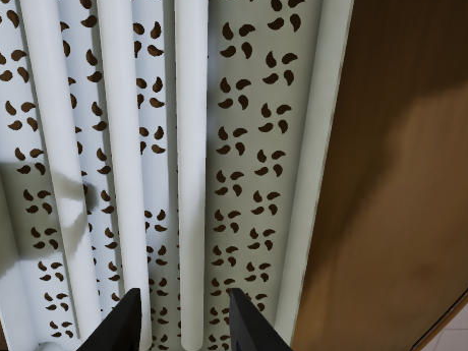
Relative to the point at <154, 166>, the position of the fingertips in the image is lower.
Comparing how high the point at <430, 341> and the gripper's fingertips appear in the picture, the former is lower.
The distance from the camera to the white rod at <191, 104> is 169 mm.
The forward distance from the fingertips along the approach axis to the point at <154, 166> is 107 mm.
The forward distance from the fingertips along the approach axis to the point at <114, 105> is 90 mm.
